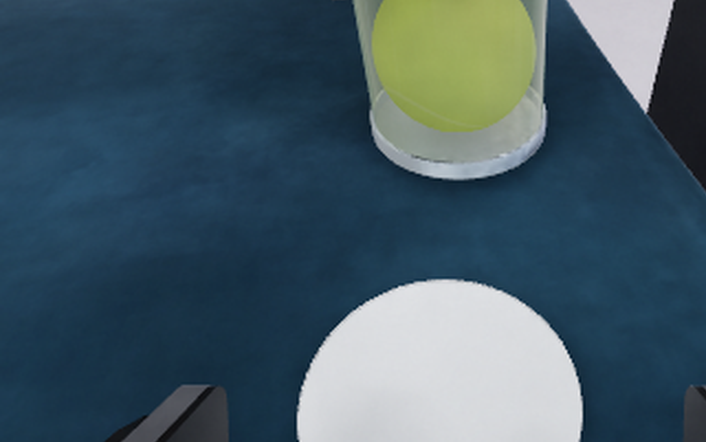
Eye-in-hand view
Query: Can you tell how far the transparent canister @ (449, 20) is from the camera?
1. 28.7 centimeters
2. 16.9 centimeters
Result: 2
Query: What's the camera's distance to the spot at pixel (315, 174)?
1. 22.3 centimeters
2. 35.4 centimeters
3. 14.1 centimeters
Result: 1
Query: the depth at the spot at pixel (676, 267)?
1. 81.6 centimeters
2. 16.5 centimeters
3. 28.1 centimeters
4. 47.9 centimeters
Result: 2
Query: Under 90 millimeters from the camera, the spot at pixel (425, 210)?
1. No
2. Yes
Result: 1
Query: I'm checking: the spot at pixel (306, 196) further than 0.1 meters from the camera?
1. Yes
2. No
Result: 1
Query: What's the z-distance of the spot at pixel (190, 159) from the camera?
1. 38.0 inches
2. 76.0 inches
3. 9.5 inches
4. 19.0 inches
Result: 3
